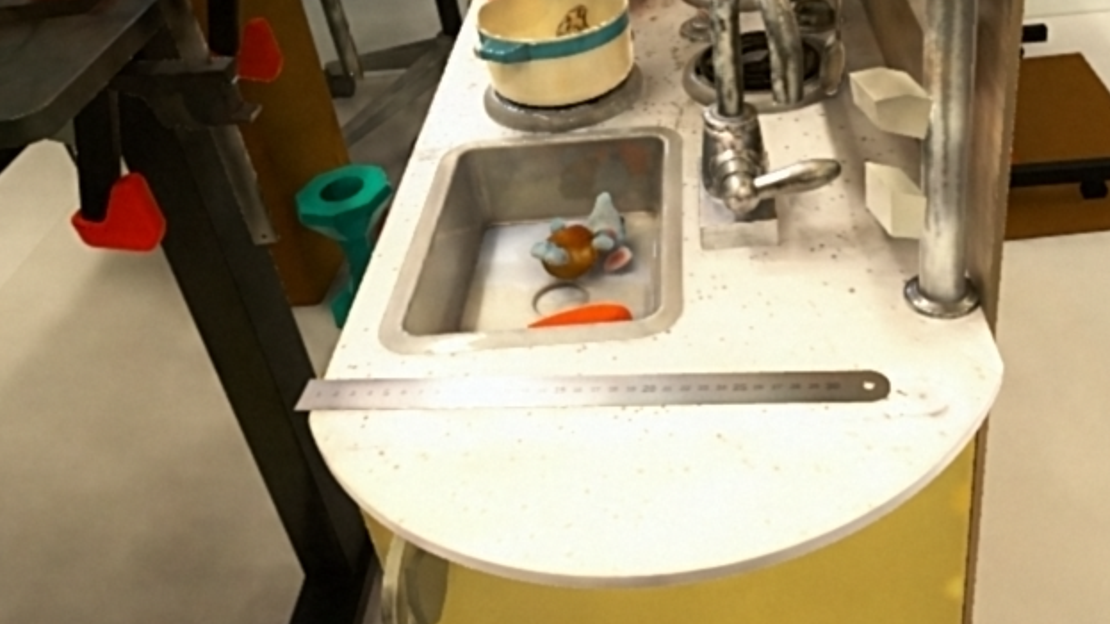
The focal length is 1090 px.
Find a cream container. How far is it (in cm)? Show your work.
Location: (514, 20)
Endpoints: (479, 54), (630, 29)
Size in pixels = √((630 - 479)² + (54 - 29)²) = 153 px
True size ≈ 12.3 cm
Depth = focal length · true size / size in pixels = 1090 · 12.3 / 153 = 87.6 cm
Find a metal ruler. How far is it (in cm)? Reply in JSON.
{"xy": [481, 394], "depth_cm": 60.5}
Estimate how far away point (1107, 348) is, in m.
1.41
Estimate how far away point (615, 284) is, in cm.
79.1
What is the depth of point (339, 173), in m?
1.58
